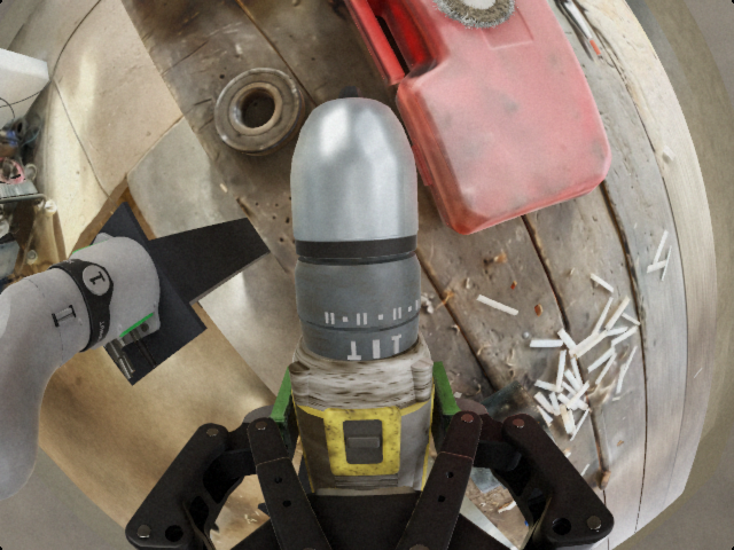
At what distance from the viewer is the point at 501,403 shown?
0.38 m

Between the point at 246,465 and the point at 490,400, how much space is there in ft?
1.29

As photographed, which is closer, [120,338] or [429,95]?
[429,95]

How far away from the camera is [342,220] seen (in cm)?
8.4

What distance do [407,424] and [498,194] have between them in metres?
0.26

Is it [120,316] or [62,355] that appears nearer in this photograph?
[62,355]

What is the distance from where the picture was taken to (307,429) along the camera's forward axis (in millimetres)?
101

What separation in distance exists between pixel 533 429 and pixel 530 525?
0.118 feet

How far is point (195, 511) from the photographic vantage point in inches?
3.08

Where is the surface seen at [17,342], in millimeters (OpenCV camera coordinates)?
(-312, 60, 150)

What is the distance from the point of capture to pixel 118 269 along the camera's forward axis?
0.33m

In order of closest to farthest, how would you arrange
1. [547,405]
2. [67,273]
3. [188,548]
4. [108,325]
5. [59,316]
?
[188,548]
[59,316]
[67,273]
[108,325]
[547,405]

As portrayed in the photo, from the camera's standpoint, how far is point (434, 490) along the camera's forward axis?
71 millimetres

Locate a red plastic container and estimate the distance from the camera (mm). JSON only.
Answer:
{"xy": [486, 87], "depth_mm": 263}

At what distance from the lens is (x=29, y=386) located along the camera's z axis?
0.476 feet

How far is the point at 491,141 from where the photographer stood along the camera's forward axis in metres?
0.28

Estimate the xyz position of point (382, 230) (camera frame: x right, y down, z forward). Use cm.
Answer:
(0.4, -1.2, 8.6)

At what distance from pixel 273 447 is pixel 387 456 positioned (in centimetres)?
3.9

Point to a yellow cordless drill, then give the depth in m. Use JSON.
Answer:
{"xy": [343, 382], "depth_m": 0.093}

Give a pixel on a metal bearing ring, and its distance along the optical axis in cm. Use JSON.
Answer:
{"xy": [287, 127], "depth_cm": 32.9}
